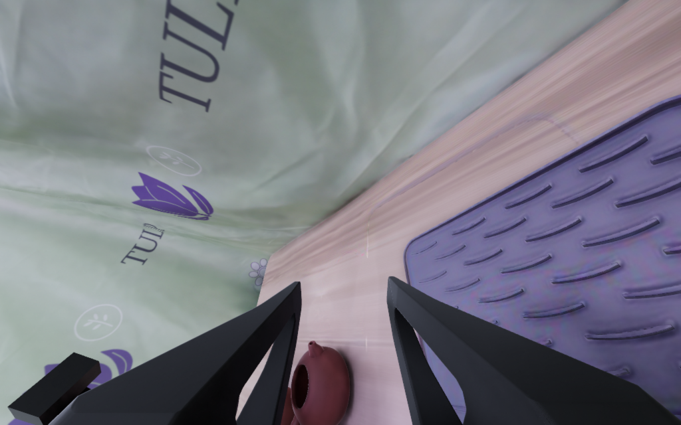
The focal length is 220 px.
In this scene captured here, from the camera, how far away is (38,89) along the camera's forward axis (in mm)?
223

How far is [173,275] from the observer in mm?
606

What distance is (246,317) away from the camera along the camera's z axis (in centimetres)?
6.3

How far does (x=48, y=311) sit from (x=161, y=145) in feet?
1.598

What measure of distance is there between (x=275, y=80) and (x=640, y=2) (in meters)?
0.305

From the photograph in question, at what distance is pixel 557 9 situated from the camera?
0.183 metres

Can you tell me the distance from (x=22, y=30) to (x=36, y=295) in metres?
0.559

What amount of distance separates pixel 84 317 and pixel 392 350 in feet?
2.192

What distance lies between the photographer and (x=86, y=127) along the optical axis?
0.276 m

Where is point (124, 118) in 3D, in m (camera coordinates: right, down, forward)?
(-0.253, -0.111, 0.257)

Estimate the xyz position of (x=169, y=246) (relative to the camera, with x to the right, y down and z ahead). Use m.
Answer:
(-0.496, 0.099, 0.635)

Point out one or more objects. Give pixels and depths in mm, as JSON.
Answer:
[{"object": "red teapot", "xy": [311, 393], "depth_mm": 234}]

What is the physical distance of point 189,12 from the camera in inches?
7.21

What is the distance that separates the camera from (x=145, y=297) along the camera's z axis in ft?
1.783

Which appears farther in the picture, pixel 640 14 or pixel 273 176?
pixel 273 176

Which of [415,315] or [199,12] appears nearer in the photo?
[415,315]

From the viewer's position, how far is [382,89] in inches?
9.91

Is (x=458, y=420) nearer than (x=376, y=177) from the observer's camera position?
Yes
